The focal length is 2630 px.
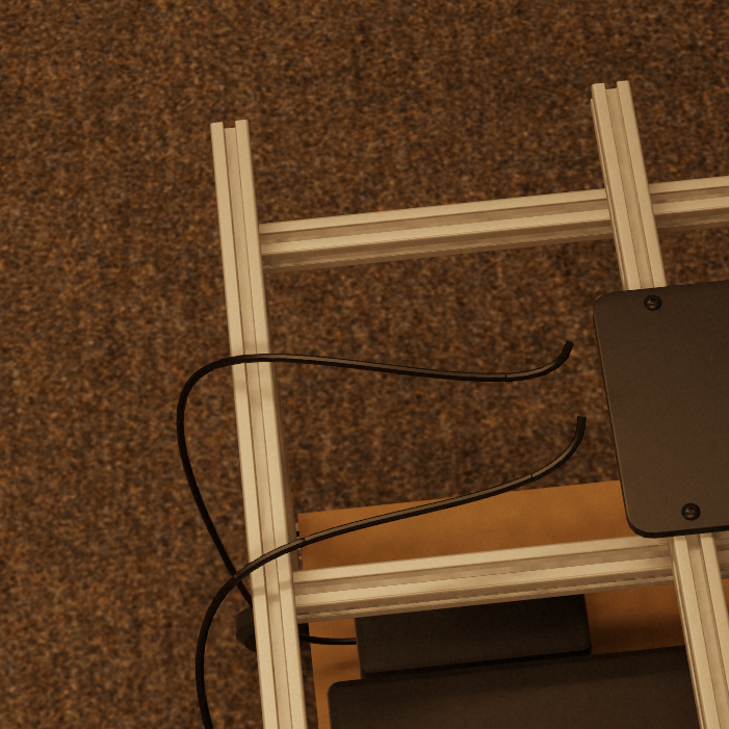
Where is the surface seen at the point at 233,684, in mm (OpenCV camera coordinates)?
(-88, 215, 1763)

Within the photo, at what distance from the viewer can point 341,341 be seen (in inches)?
74.52

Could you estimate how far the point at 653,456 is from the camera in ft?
4.07

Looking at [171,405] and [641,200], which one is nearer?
[641,200]

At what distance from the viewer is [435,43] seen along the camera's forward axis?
79.62 inches

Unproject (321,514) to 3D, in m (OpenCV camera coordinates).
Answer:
(-0.027, 0.093, 1.634)

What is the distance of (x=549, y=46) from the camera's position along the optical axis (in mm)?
2017

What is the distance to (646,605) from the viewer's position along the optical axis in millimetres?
1596

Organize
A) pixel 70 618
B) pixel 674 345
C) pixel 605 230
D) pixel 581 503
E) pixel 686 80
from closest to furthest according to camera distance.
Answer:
pixel 674 345
pixel 605 230
pixel 581 503
pixel 70 618
pixel 686 80

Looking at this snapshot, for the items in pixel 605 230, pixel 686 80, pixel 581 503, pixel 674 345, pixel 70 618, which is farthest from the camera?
pixel 686 80

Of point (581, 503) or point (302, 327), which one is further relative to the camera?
point (302, 327)

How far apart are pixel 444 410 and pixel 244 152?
0.55 metres

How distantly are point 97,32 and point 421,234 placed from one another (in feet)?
2.50

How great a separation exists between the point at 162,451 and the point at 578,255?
338 millimetres

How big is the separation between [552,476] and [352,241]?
1.747ft

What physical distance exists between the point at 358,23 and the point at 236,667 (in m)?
0.54

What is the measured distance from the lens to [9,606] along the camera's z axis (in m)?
1.80

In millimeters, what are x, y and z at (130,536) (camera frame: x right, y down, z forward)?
(-162, 119, 1820)

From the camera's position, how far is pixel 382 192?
1955 mm

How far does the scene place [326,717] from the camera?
1567 mm

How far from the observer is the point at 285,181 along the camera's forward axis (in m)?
1.96

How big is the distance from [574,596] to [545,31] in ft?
2.00

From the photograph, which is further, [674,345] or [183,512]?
[183,512]
